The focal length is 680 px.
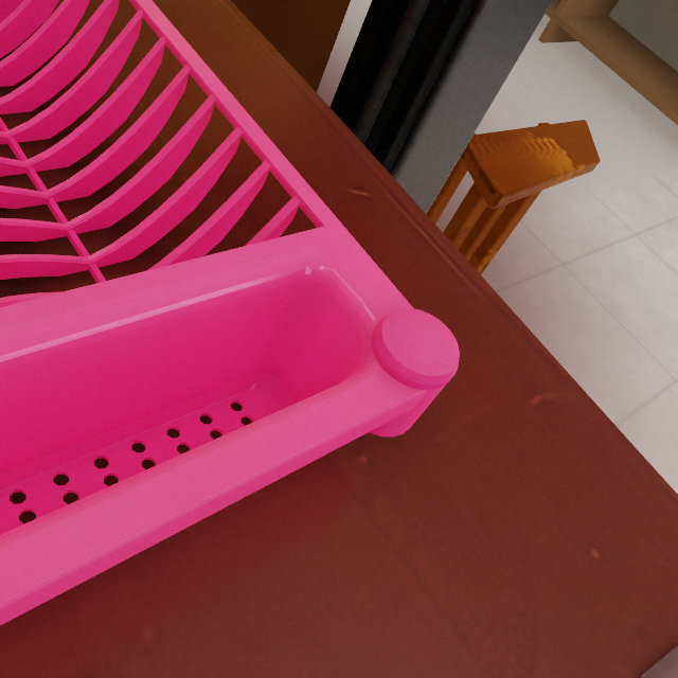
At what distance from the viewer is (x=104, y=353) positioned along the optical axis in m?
0.193

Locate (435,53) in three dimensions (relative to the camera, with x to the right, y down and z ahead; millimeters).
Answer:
(78, -229, 544)

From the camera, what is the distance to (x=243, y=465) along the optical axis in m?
0.173

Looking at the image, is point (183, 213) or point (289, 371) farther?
point (183, 213)

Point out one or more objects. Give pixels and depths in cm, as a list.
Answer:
- pink plastic rack (403, 338): 21.1 cm

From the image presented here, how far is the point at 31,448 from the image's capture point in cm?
20.4

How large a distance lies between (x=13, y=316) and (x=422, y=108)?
48.3 cm

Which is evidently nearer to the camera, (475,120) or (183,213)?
(183,213)

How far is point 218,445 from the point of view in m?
0.175

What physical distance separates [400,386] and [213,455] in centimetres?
6.5

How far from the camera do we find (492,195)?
1.014 meters

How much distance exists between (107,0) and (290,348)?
0.592 feet

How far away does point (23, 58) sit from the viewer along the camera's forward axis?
0.317 meters

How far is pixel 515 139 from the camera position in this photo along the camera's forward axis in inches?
44.79

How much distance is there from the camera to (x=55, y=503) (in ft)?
0.684

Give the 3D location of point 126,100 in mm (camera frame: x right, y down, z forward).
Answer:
(-92, -104, 295)

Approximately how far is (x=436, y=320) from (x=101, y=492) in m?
0.117

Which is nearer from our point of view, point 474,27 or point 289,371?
point 289,371
